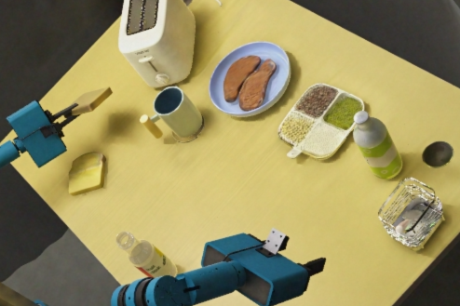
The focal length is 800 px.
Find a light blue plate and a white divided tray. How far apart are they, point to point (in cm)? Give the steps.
Light blue plate: at (283, 63), depth ≈ 191.0 cm
White divided tray: at (308, 119), depth ≈ 177.8 cm
Offset in the image plane ≈ 15.3 cm
Depth offset = 191.0 − 177.8 = 13.2 cm
Distance = √(offset in the image plane² + depth offset²) = √(15.3² + 13.2²) = 20.2 cm
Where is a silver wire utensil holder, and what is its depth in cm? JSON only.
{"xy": [408, 240], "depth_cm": 149.0}
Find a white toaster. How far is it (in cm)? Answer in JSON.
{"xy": [171, 32], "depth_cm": 195.9}
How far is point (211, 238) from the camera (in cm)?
177.6
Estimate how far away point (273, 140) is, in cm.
182.4
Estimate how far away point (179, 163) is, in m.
1.92
